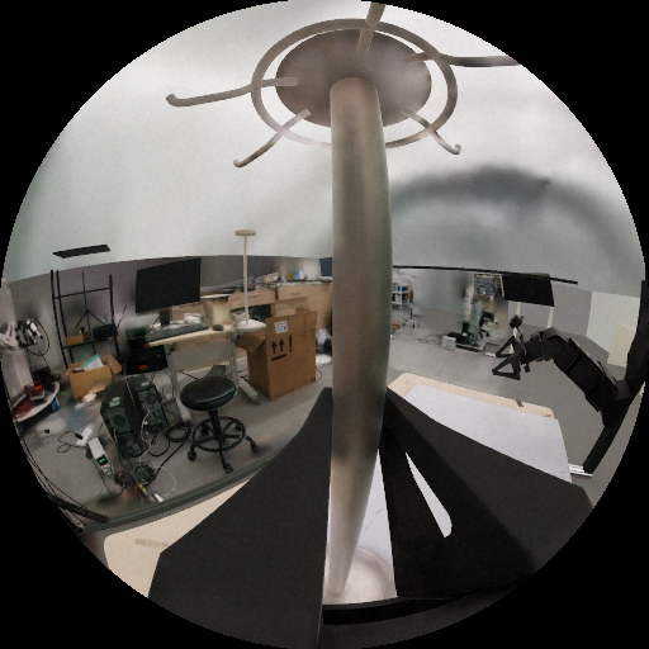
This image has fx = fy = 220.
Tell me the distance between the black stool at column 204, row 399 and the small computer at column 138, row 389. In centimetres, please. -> About 63.2 centimetres.
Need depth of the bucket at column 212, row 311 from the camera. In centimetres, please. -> Depth: 140.3 centimetres.
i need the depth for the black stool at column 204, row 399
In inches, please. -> Close to 35.2 inches.
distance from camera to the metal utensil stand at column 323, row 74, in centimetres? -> It's 4.2 centimetres away.
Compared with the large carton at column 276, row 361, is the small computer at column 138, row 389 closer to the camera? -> yes
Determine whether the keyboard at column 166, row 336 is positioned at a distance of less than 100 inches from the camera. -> yes
